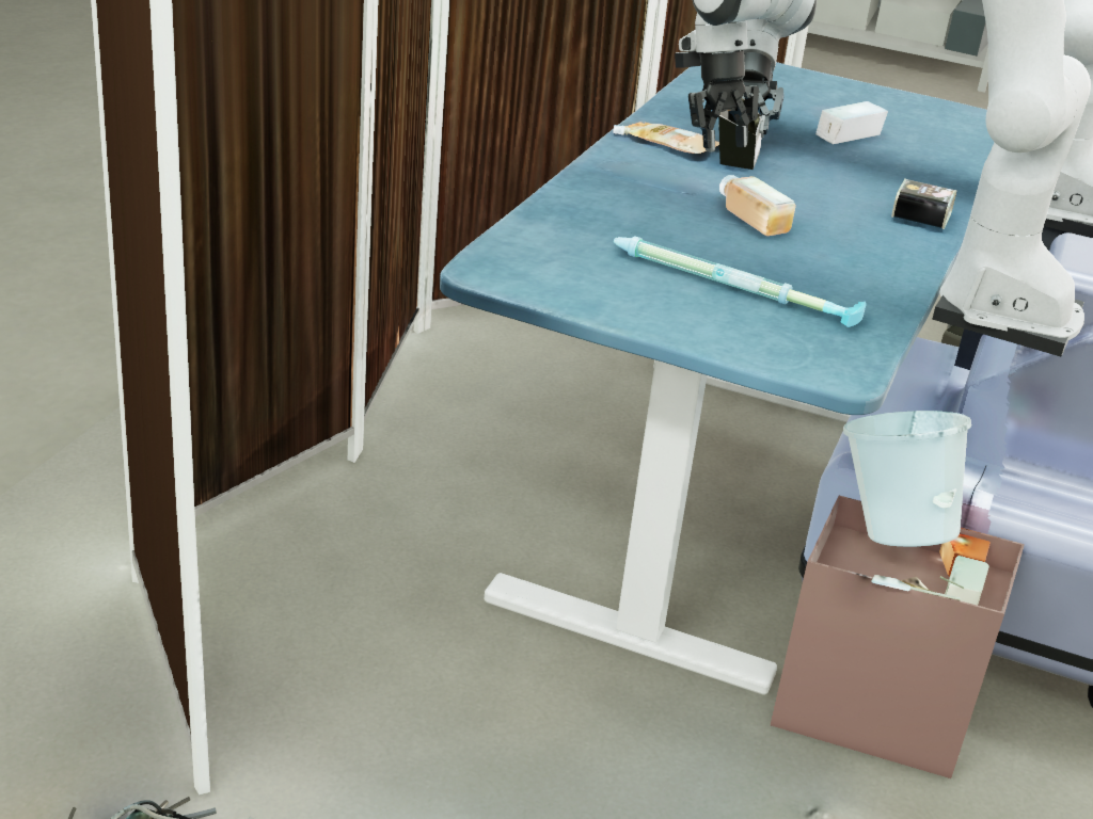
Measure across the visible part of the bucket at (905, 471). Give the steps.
True size: about 16.9 cm
Edges: (857, 478), (963, 478)
Size in the image = 963 - 857 = 106 px
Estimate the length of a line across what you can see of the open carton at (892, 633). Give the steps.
True size: about 31.3 cm
Edges: (797, 606), (989, 661)
Size in the image = sqrt((989 - 797)^2 + (661 - 606)^2) = 200 px
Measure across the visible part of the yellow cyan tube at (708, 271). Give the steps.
True size: about 41.8 cm
Edges: (619, 246), (863, 316)
Size in the image = sqrt((863 - 619)^2 + (316 - 246)^2) = 254 px
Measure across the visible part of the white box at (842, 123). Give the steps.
True size: about 15.0 cm
Edges: (816, 129), (886, 115)
Size in the image = sqrt((886 - 816)^2 + (129 - 115)^2) = 71 px
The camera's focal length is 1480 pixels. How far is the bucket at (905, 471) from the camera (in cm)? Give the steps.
Depth = focal length * true size / size in the image = 1480 * 16.9 / 106 = 236.0 cm
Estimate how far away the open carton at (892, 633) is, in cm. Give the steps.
Depth = focal length * true size / size in the image = 1480 * 31.3 / 200 = 231.6 cm
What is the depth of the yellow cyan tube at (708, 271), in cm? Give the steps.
Depth = focal length * true size / size in the image = 1480 * 41.8 / 254 = 243.6 cm
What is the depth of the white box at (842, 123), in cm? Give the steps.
Depth = focal length * true size / size in the image = 1480 * 15.0 / 71 = 312.7 cm
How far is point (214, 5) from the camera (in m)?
2.401
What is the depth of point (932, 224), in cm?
263.7
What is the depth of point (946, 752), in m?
2.480
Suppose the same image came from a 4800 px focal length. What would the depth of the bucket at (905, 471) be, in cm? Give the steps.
Depth = focal length * true size / size in the image = 4800 * 16.9 / 106 = 765.3 cm
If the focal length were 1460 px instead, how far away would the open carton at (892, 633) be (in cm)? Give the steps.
Depth = focal length * true size / size in the image = 1460 * 31.3 / 200 = 228.5 cm
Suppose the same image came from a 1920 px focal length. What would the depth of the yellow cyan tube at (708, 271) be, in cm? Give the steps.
Depth = focal length * true size / size in the image = 1920 * 41.8 / 254 = 316.0 cm
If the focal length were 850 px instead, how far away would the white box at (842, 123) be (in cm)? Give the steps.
Depth = focal length * true size / size in the image = 850 * 15.0 / 71 = 179.6 cm
